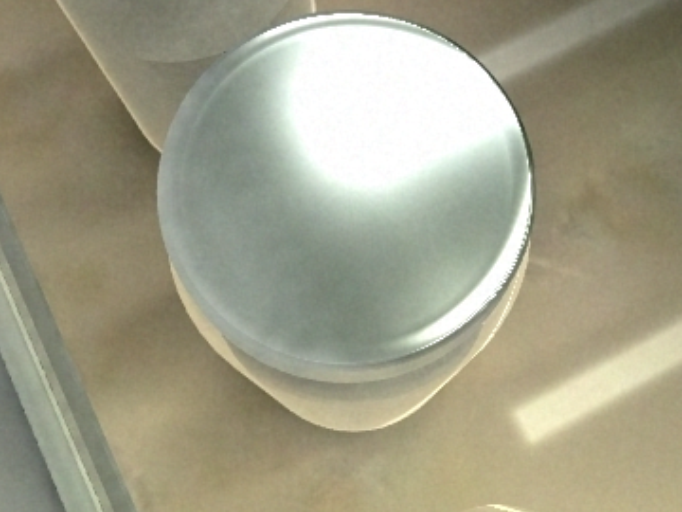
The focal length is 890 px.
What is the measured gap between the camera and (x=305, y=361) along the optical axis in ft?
0.41

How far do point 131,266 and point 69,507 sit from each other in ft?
0.26

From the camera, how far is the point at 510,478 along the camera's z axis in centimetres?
26.6

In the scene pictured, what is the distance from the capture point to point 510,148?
132 mm

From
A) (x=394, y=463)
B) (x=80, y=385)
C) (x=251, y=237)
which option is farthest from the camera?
(x=80, y=385)

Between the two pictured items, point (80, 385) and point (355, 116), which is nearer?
point (355, 116)

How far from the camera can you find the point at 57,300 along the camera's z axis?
281mm

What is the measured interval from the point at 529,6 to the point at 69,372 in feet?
0.66

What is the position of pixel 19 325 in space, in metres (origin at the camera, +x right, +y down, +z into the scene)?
(-0.108, 0.023, 0.300)

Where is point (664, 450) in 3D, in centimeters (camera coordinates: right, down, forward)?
(9.7, 5.8, 26.7)

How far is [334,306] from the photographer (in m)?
0.13

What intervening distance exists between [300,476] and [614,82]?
0.16 metres

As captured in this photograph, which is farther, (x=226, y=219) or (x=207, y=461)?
(x=207, y=461)

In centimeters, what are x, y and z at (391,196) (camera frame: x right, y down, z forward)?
(0.7, -0.9, 13.0)

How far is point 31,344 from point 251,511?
0.10 meters

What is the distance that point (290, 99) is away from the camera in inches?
5.27

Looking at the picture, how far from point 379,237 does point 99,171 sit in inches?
7.25

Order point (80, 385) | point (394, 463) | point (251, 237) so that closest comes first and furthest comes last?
point (251, 237) → point (394, 463) → point (80, 385)

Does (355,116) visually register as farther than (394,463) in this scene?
No

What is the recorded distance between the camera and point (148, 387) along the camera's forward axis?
27.4 cm

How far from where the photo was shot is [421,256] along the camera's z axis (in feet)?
0.42

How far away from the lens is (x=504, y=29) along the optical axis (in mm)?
299

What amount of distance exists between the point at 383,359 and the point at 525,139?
1.54 inches
